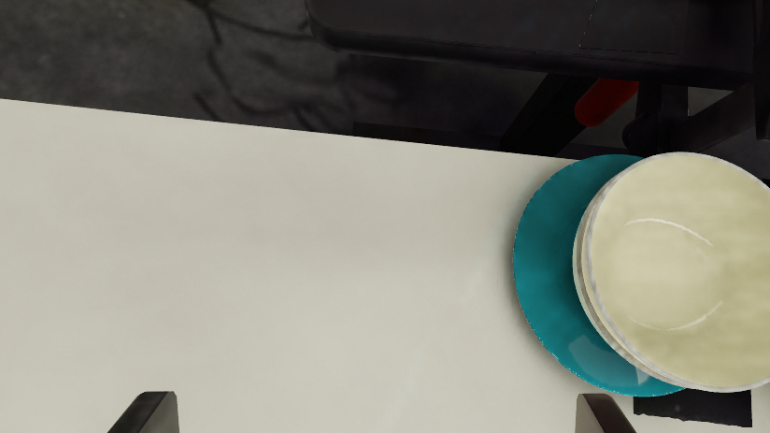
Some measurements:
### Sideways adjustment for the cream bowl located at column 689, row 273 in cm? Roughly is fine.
12 centimetres right

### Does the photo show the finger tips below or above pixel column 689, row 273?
below

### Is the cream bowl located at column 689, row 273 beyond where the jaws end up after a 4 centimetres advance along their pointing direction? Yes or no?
yes

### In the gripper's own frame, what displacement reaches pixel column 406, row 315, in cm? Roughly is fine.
1 centimetre right, 2 centimetres down, 9 centimetres forward

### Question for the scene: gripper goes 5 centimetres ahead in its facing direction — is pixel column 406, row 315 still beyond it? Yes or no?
yes

